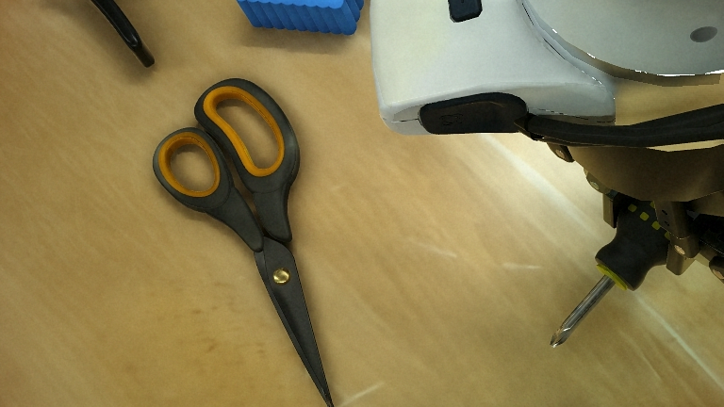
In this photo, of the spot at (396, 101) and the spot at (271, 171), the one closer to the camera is the spot at (396, 101).
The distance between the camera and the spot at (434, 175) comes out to 58.2 centimeters.
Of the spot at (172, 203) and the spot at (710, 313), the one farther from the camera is the spot at (172, 203).
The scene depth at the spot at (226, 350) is 57.1 centimeters.
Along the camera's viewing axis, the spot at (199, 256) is 59.3 centimeters out.
